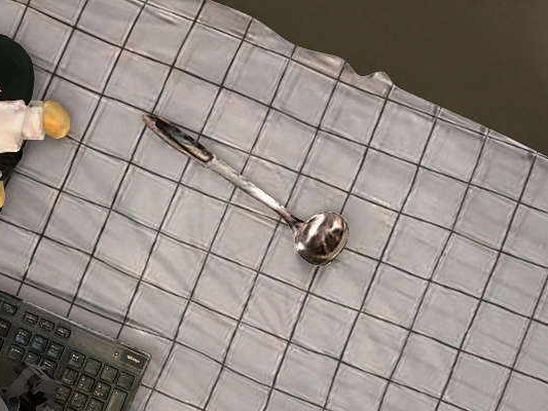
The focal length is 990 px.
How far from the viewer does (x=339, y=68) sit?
1.099 meters

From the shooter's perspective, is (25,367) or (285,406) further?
(285,406)

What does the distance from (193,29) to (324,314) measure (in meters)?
0.350

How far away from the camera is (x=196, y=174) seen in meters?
1.087

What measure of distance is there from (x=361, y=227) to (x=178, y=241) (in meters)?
0.201

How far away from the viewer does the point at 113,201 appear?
3.557 feet

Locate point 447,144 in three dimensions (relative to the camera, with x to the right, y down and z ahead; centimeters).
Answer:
(19.2, -6.8, 108.8)

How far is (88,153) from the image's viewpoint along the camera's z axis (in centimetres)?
109.0

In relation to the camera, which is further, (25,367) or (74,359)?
(74,359)

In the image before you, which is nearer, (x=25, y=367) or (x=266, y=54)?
(x=25, y=367)

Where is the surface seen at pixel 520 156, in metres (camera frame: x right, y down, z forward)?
(0.272, -0.054, 1.085)

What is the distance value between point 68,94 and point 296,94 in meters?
0.254

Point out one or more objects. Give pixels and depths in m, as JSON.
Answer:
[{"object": "silver ladle", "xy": [313, 239], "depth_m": 1.076}]

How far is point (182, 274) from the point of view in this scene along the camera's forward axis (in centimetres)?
107.4

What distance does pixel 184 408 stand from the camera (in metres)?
1.058

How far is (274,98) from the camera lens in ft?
3.594

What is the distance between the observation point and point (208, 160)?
42.33 inches
